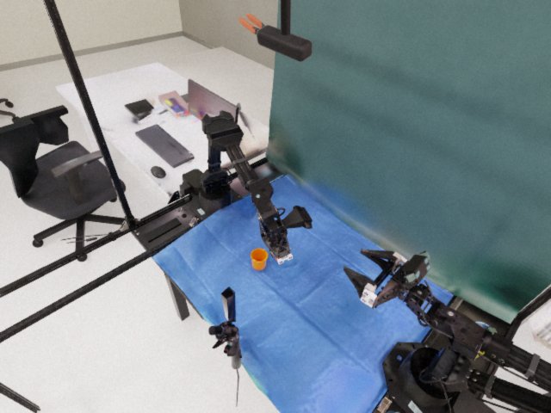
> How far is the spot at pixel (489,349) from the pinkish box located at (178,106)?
Roughly 183 cm.
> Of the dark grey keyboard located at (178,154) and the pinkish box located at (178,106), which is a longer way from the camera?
The pinkish box.
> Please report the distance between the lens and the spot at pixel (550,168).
Roughly 79 cm.
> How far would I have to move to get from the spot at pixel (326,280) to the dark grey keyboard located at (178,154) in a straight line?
Roughly 95 cm.
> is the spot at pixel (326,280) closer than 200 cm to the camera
Yes.
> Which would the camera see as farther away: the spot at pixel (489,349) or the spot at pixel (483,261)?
The spot at pixel (483,261).
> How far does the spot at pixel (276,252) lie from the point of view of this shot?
Roughly 91 cm.
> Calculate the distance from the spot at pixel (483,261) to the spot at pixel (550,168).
Roughly 34 cm.
